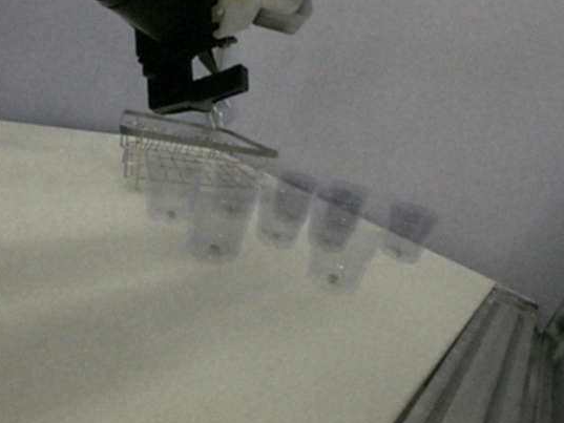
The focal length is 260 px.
- est. distance the wire dish rack at (174, 139) to the clear cup at (277, 206): 0.24 m
- point (18, 49) camera range: 0.72 m
- camera range to point (455, 346): 0.31 m
- depth of the clear cup at (277, 206): 0.36 m
- the wire dish rack at (174, 139) z distance from camera: 0.45 m
- point (89, 236) camera depth: 0.31 m
